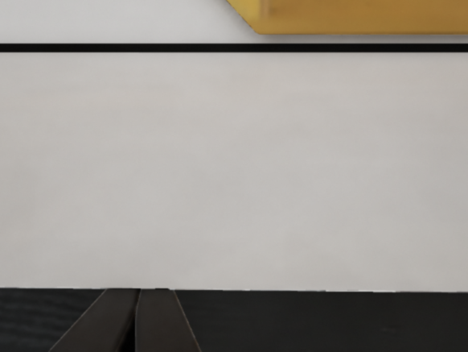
From the fingertips, the distance to point (27, 228) comes to 0.027 metres.
From the fingertips, the distance to point (79, 175) comes to 0.032 metres.
From the fingertips, the distance to point (387, 16) comes to 0.115 metres.
